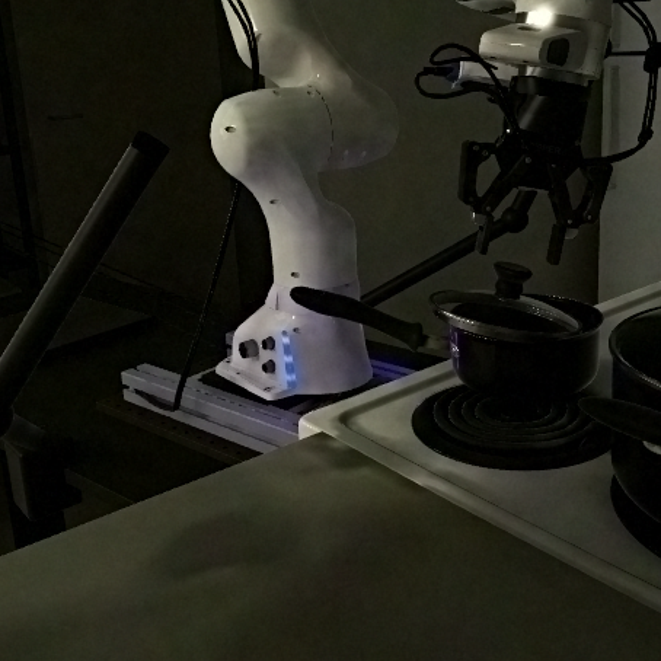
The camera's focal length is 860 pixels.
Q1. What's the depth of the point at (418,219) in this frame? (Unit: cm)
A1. 240.5

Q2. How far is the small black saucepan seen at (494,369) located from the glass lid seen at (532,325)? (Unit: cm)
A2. 5.5

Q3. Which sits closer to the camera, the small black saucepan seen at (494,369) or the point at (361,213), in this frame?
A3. small black saucepan seen at (494,369)

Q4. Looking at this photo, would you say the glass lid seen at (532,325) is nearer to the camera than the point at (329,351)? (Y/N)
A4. Y

